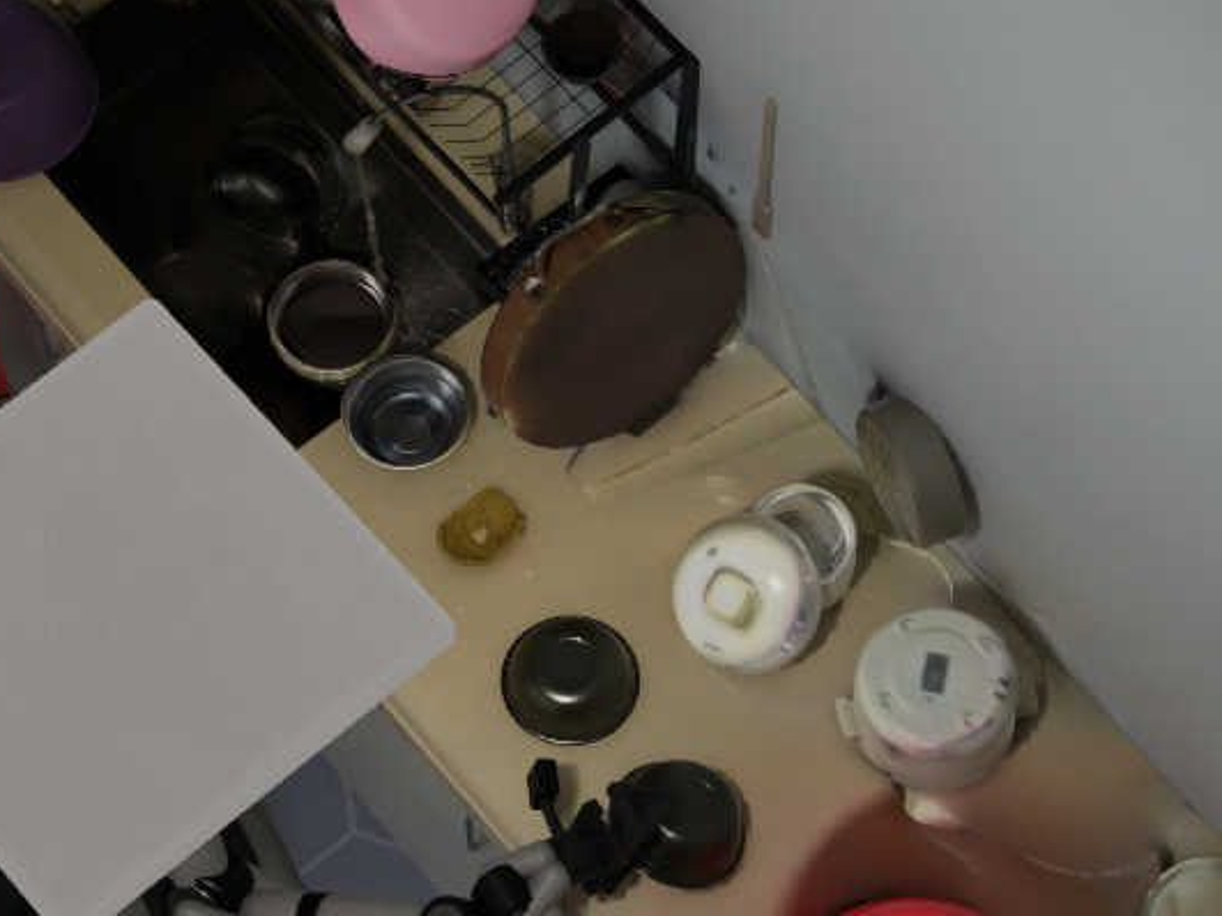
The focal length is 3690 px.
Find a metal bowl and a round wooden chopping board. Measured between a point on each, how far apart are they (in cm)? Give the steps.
Metal bowl: pixel (429, 424), depth: about 420.6 cm
Round wooden chopping board: pixel (622, 318), depth: about 402.2 cm
Offset across the image: about 24.4 cm
Depth offset = 420.6 - 402.2 = 18.4 cm
Total distance = sqrt(offset across the image^2 + depth offset^2) = sqrt(24.4^2 + 18.4^2) = 30.6 cm
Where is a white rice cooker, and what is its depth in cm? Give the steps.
Pixel: (965, 696)
Edge pixels: (881, 772), (988, 626)
Size in the image = sqrt((988 - 881)^2 + (772 - 626)^2) = 181 px
Physical size: about 19.8 cm
Depth = focal length * physical size / size in the image = 3690 * 19.8 / 181 = 403.7 cm
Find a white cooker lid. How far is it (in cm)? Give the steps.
Pixel: (742, 620)
Edge pixels: (704, 529), (791, 660)
Size in the image = sqrt((791 - 704)^2 + (660 - 529)^2) = 157 px
Physical size: about 17.1 cm
Depth = focal length * physical size / size in the image = 3690 * 17.1 / 157 = 401.9 cm
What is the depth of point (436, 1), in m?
3.796
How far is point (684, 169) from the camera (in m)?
4.033
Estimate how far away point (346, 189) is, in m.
4.601
